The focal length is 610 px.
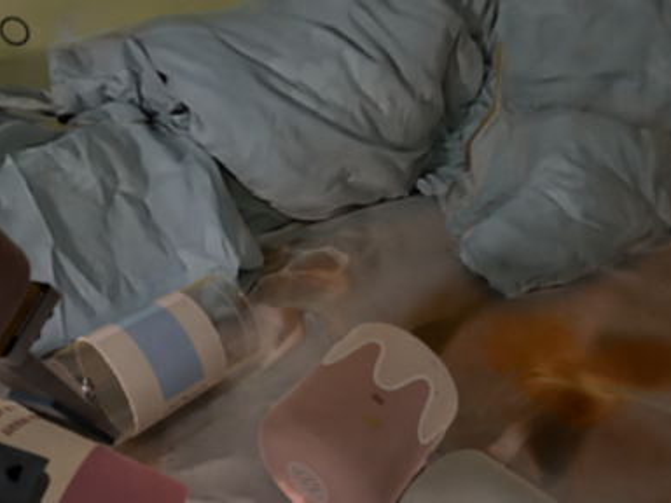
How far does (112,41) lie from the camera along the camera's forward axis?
0.62m

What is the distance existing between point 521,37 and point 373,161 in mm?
238

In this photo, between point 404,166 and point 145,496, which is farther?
point 404,166

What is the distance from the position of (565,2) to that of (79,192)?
0.57 metres

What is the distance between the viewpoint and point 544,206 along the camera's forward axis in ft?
1.84

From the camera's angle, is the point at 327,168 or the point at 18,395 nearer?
the point at 18,395

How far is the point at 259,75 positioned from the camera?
604mm

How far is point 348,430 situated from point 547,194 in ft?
1.18

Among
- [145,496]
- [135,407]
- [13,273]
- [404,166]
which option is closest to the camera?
[13,273]

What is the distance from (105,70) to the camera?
627 millimetres

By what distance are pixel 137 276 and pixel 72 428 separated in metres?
0.32

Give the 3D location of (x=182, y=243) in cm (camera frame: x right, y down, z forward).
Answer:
(-14.1, -0.7, 56.4)

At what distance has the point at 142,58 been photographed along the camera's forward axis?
2.070ft

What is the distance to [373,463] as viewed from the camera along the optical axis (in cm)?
30.1

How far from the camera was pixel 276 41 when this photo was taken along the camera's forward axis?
621 millimetres

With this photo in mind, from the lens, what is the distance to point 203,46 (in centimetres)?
61.3

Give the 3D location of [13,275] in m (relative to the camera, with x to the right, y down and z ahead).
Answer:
(-0.095, 0.007, 0.180)

